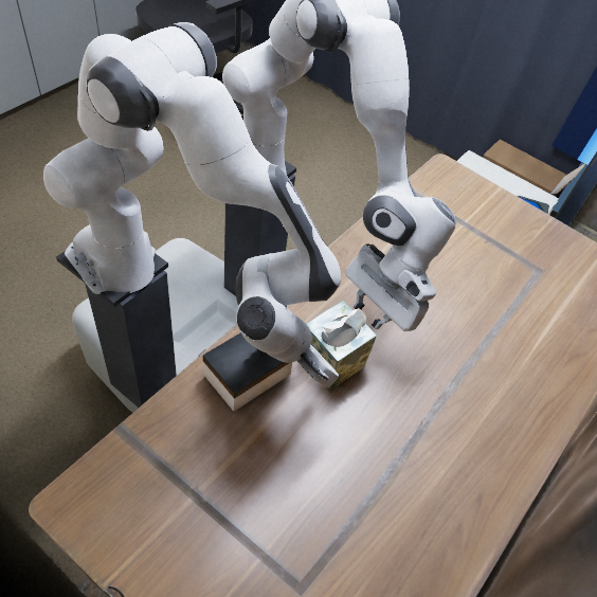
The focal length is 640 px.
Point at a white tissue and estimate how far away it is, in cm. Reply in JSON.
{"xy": [356, 323], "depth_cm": 136.4}
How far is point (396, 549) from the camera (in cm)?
120.5
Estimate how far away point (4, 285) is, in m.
2.54
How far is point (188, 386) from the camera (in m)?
1.36
